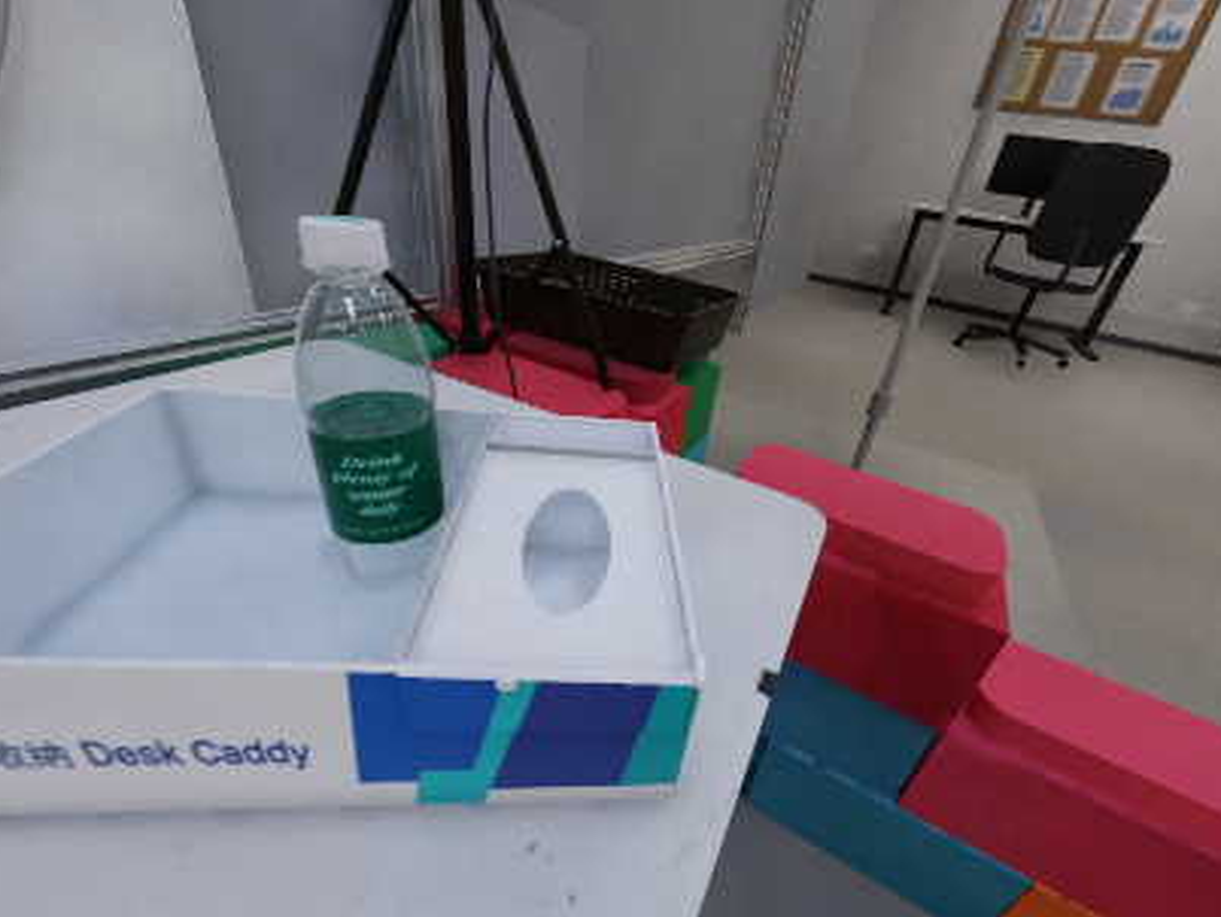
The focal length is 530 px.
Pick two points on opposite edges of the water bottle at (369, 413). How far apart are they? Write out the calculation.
Physical size ≈ 16.7 cm
Edge pixels: (340, 264), (403, 582)
Apparent size = √((403 - 340)² + (582 - 264)²) = 324 px
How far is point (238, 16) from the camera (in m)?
0.624
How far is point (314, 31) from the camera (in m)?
0.698
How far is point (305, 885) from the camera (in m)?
0.183
